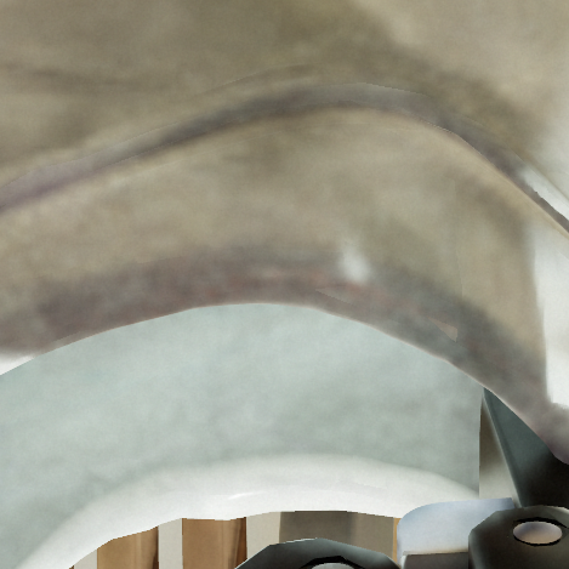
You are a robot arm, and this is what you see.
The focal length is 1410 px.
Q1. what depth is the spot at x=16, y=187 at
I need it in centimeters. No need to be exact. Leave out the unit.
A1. 14

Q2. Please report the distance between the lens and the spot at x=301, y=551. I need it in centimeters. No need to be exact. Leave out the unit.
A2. 12

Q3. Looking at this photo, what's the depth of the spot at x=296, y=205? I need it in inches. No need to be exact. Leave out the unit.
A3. 5

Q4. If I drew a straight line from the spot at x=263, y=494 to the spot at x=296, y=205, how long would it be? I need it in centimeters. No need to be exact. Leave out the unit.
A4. 7

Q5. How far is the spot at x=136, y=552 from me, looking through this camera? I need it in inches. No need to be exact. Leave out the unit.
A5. 21

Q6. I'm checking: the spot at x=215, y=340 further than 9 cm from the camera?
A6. yes

